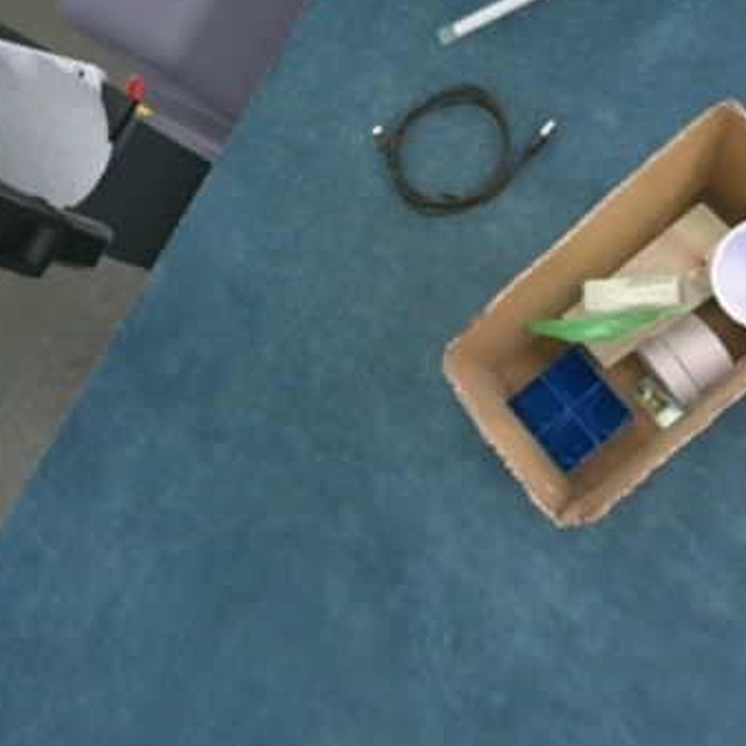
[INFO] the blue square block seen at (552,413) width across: 64 mm
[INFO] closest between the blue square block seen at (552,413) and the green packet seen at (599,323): The green packet
